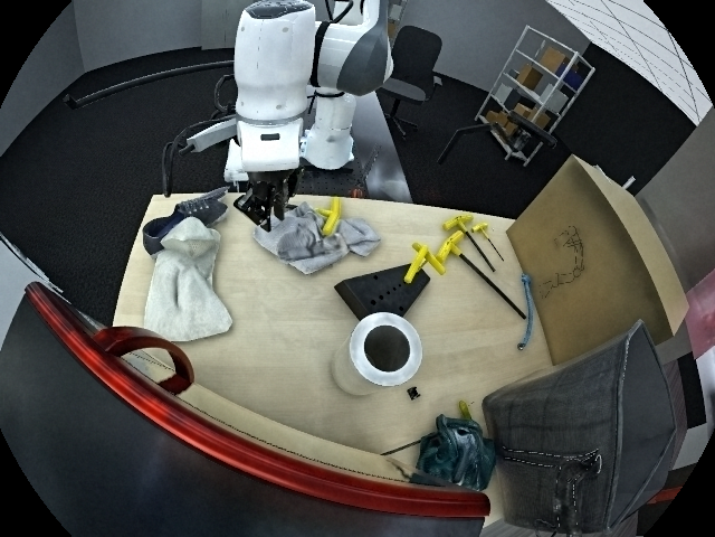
Tell me: the cardboard box at (581, 251) or the silver metal cylinder at (390, 341), which is nearer the camera?
A) the cardboard box B) the silver metal cylinder
Answer: B)
Tell me: the dark grey container at (573, 416) or the white cloth at (181, 303), which is nearer the camera?
A) the white cloth B) the dark grey container
Answer: B)
Tell me: the grey cloth at (311, 254) or the spot at pixel (609, 359), which is nearer the camera?
A) the grey cloth at (311, 254) B) the spot at pixel (609, 359)
Answer: B)
Tell me: the spot at pixel (480, 446) or the dark grey sneaker at (213, 216), which is nearer the camera?
A) the dark grey sneaker at (213, 216) B) the spot at pixel (480, 446)
Answer: B)
